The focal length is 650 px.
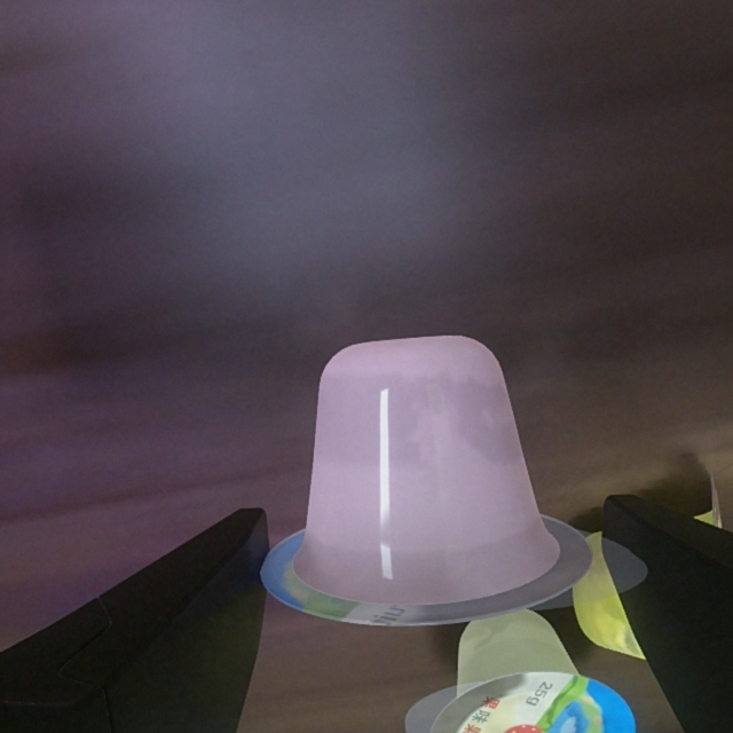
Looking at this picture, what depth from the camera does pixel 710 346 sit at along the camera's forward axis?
14.7 cm

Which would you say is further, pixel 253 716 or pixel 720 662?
pixel 253 716

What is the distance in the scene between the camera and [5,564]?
0.175m

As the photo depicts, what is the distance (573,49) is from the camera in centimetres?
12.0

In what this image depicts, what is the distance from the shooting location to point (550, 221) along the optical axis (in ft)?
0.440

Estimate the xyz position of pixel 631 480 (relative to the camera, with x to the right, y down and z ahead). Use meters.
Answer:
(0.066, 0.029, 0.164)

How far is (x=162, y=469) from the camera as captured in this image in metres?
0.161

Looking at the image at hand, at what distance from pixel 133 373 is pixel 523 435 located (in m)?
0.093

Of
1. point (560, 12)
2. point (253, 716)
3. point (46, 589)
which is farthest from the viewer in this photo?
point (253, 716)

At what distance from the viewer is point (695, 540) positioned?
81 millimetres

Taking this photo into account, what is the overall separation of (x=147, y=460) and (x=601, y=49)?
133 millimetres

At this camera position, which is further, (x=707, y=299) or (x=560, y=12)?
(x=707, y=299)

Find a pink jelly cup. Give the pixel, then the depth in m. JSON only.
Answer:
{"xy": [367, 551], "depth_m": 0.085}

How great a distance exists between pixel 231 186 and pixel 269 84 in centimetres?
2.1

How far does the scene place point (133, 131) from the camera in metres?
0.126

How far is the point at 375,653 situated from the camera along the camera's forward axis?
191 mm

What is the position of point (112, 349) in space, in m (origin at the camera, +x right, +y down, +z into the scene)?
(-0.057, -0.004, 0.147)
